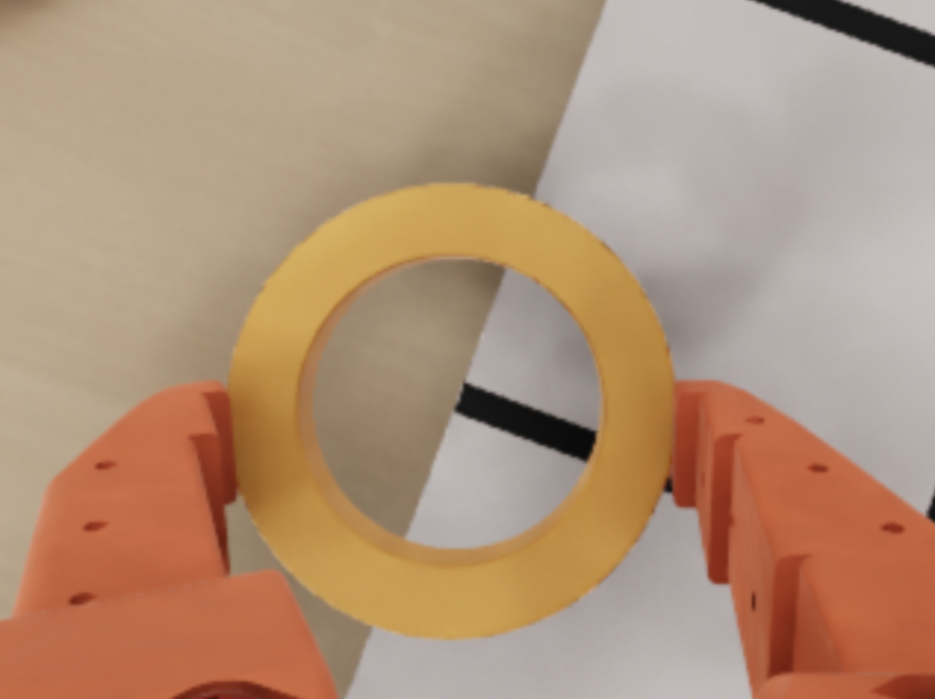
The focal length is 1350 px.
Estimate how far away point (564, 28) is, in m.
0.167
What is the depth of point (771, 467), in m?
0.105
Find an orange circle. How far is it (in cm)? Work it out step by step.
Position in the image: (547, 255)
Opposite edges: (451, 182), (451, 640)
Size in pixels = 640 - 182 = 458 px
Real size ≈ 4.2 cm
Distance = focal length · real size / size in pixels = 1350 · 4.2 / 458 = 12.4 cm
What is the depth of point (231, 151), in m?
0.166
